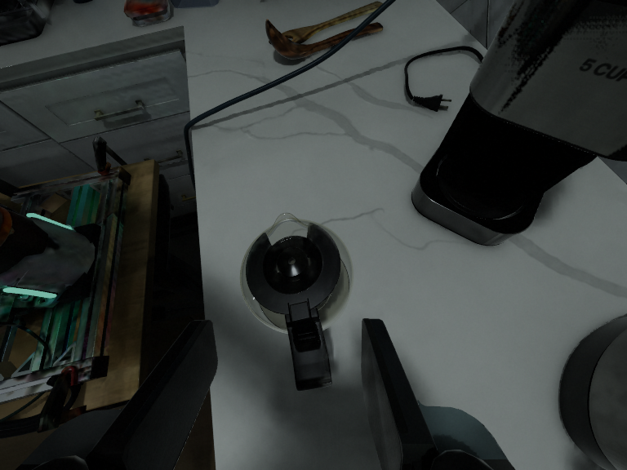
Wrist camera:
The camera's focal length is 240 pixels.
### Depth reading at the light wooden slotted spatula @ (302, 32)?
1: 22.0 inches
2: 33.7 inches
1

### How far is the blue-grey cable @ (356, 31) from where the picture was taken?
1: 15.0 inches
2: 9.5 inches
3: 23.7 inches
1

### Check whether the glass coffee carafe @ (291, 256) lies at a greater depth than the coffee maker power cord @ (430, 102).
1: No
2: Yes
1

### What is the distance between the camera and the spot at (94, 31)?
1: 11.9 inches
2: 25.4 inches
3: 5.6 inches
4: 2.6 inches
2

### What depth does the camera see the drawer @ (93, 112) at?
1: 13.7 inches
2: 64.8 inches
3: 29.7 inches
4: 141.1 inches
3

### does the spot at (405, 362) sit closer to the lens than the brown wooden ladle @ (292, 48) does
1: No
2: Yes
2

